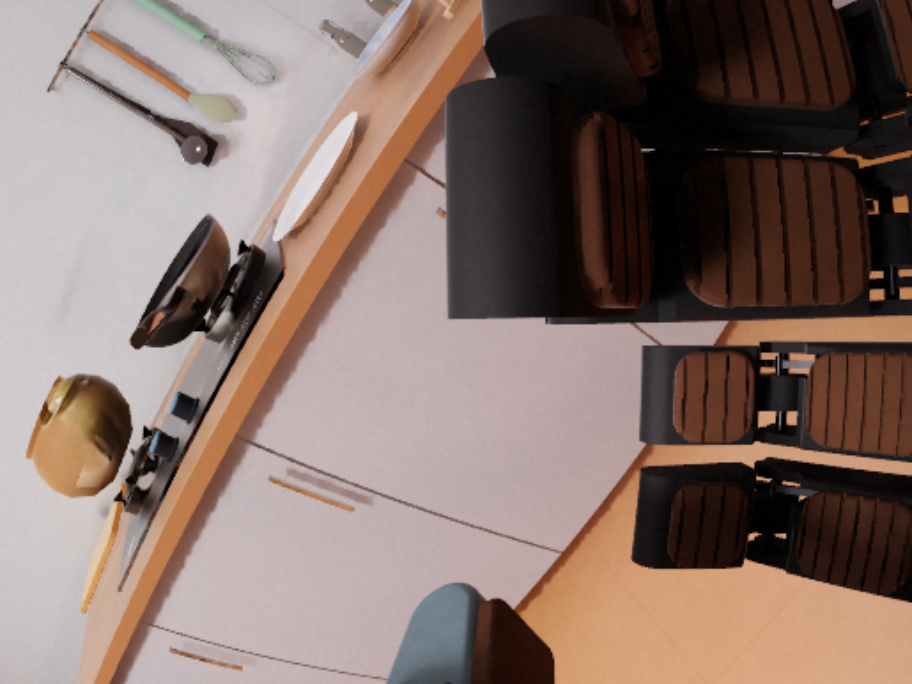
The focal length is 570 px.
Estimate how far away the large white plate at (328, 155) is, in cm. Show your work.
Real size ≈ 24.0 cm
Opposite edges: (278, 240), (357, 114)
Apparent size = sqrt((357 - 278)^2 + (240 - 114)^2) = 149 px
Distance = focal length * real size / apparent size = 570 * 24.0 / 149 = 91.8 cm
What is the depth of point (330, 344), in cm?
78.2
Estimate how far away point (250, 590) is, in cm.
87.2
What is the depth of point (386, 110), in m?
0.801
